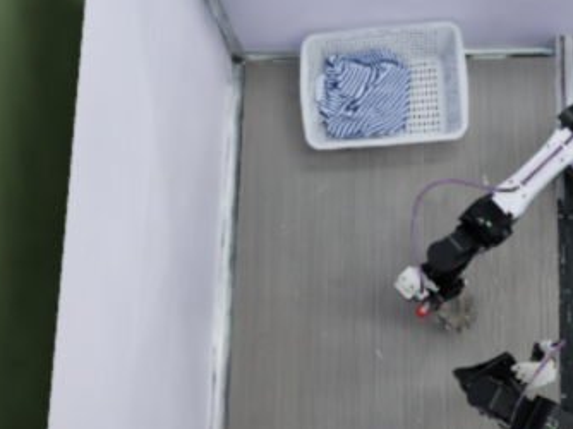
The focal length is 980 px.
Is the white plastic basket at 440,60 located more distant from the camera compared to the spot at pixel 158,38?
yes

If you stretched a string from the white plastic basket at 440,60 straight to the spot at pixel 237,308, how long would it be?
roughly 2.4 feet

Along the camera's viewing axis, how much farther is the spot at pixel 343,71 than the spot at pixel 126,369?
roughly 2.1 feet

